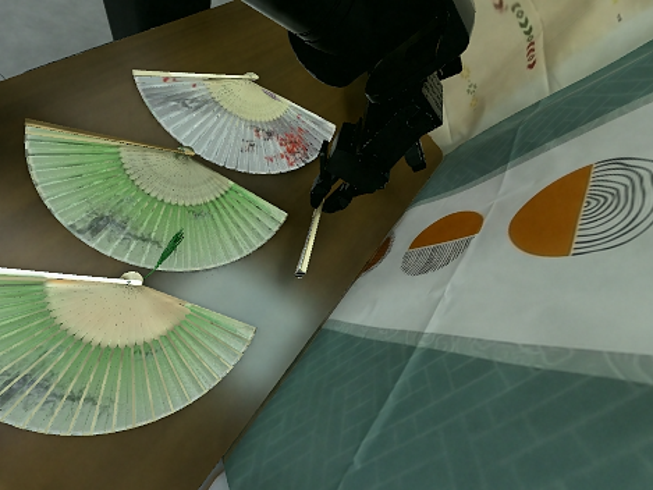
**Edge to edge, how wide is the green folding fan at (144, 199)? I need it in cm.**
It measures about 19.2 cm.

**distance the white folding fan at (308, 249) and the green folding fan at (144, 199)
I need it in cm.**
Straight line: 26.4 cm.

